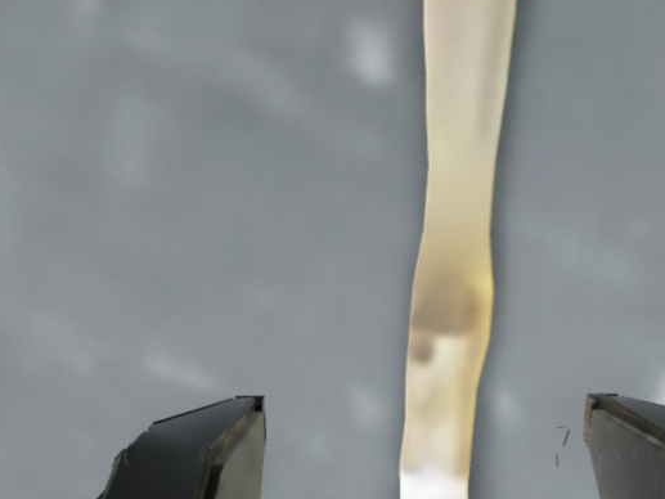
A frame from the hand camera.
Would you say the point at (202, 413) is behind the thin utensil at (462, 147), depth-wise, from the camera's view? no
In terms of distance to the camera, which is greater: the point at (459, 156) or the point at (256, 488)? the point at (459, 156)
For this image, determine the depth of the point at (463, 322). Measure in inches. 5.9 inches
Using depth, how far is the point at (459, 156) from the point at (191, 482)? Measure in inches. 3.2 inches
